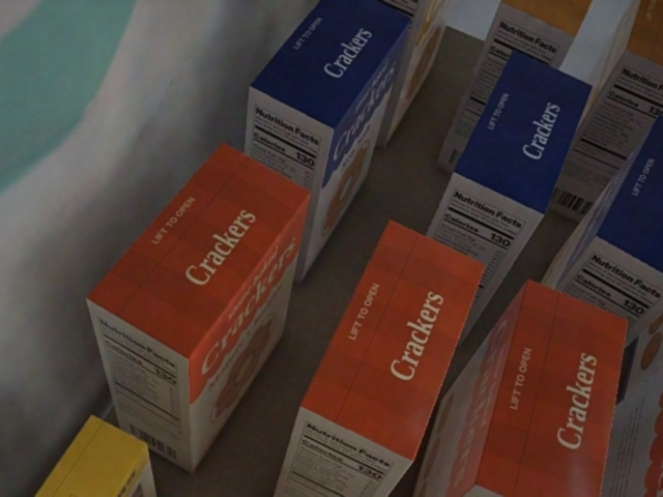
**distance camera point column 395, row 313
[centimeters] Use a full sentence.**
The estimated depth of point column 395, row 313 from the camera is 44.6 cm.

**checking depth order, point column 77, row 261 or point column 495, row 478 nearer the camera? Use a full sentence.**
Between point column 77, row 261 and point column 495, row 478, the lens is nearest to point column 495, row 478.

**Please compute the straight-line distance between point column 567, row 419 and point column 315, row 403. [centimeters] Use a full sentence.**
From point column 567, row 419 to point column 315, row 403 it is 14.2 cm.

**What's the z-distance of point column 315, row 403 from the camera? [centimeters] Use a full sentence.**
The camera sees point column 315, row 403 at a depth of 41.0 cm.

**What is the distance between the camera and point column 501, row 348? [centimeters] Use a full sentence.**
Measured from the camera, point column 501, row 348 is 47.3 cm away.

**What's the straight distance from point column 501, row 348 over to point column 395, row 313? [centimeters] Use a full sentence.**
The straight-line distance between point column 501, row 348 and point column 395, row 313 is 7.7 cm.

**Tell me the distance from the viewpoint to point column 462, row 441. [centimeters] Use a full sentence.**
Looking through the camera, point column 462, row 441 is about 48.0 cm away.

**Depth estimate for point column 567, row 419, please. [centimeters] Use a full sentence.**
The distance between the lens and point column 567, row 419 is 42.8 cm.

